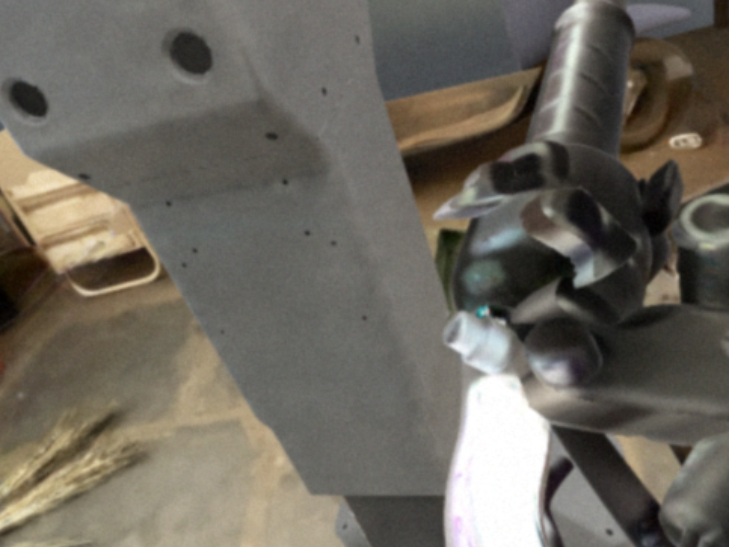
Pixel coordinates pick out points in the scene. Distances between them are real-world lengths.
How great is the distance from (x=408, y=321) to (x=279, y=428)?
19.1 cm

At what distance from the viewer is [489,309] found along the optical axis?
0.187 m

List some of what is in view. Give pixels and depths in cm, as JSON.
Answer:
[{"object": "straw broom", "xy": [91, 470], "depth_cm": 189.6}]

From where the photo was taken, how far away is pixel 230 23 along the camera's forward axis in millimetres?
344

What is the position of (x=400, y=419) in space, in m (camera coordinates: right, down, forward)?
(0.034, 0.135, 0.609)

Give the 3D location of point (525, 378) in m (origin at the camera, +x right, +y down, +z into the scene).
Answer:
(0.041, 0.026, 0.165)

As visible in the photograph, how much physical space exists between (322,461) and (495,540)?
558 millimetres

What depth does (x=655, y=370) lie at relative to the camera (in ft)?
0.509

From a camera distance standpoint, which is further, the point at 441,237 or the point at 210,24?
the point at 441,237

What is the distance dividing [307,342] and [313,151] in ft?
0.648

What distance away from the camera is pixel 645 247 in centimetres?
18.4

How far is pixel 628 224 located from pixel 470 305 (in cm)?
4.9

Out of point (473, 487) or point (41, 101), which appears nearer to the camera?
point (473, 487)

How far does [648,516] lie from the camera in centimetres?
16.5

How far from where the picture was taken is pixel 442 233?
1990 millimetres

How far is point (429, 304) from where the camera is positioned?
636 mm

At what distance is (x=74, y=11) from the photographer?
0.355m

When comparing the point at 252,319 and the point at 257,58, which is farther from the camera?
the point at 252,319
